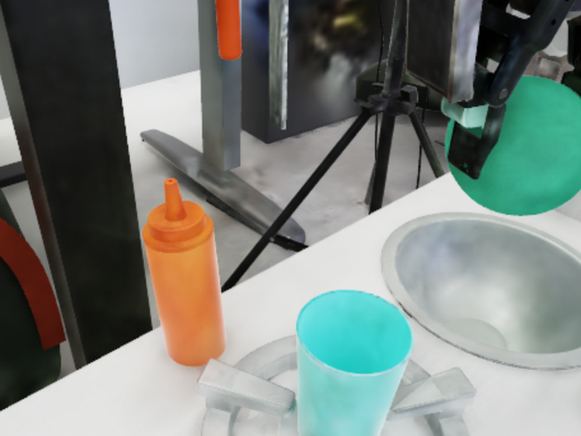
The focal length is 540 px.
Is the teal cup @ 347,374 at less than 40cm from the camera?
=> yep
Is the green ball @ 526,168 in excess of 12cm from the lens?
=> yep
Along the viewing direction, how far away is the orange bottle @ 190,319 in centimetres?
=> 28.2
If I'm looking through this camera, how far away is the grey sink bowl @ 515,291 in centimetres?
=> 44.0
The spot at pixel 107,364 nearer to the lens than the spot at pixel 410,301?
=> yep
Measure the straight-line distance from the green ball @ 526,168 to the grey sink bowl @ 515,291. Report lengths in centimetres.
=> 24.1
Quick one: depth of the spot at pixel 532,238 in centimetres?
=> 43.2
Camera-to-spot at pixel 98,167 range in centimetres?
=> 47.0
